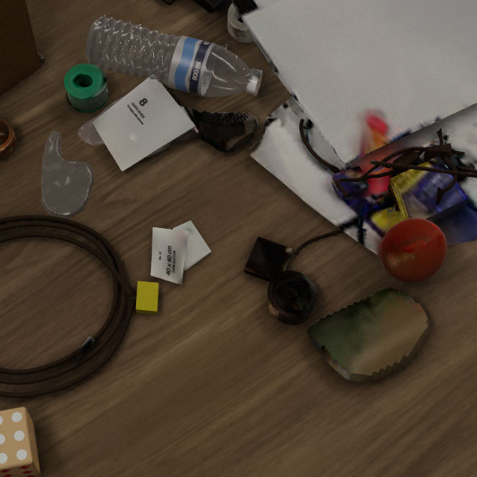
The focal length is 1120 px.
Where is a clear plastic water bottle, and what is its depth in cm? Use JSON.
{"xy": [109, 39], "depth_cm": 126.6}
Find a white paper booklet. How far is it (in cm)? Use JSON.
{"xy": [166, 121], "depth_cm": 126.6}
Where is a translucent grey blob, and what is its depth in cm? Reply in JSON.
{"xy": [62, 185], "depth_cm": 124.7}
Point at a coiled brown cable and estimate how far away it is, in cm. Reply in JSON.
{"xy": [80, 357], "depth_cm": 115.1}
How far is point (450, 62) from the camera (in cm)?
126.4
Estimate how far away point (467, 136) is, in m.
1.25
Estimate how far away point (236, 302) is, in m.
1.19
